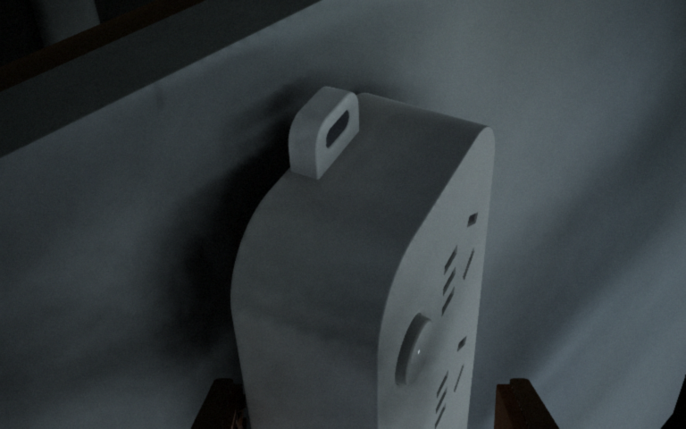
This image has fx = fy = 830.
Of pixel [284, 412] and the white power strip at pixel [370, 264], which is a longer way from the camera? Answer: Pixel [284, 412]
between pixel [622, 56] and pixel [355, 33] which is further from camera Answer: Pixel [622, 56]
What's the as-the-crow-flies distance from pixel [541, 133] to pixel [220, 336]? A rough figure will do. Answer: Around 5 inches
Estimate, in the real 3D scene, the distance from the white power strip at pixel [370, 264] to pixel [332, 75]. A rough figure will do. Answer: Around 2 inches
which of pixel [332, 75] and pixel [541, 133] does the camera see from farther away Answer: Pixel [541, 133]
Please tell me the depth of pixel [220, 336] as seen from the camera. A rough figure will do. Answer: Around 8 inches
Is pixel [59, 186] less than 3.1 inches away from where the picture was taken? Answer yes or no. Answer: No
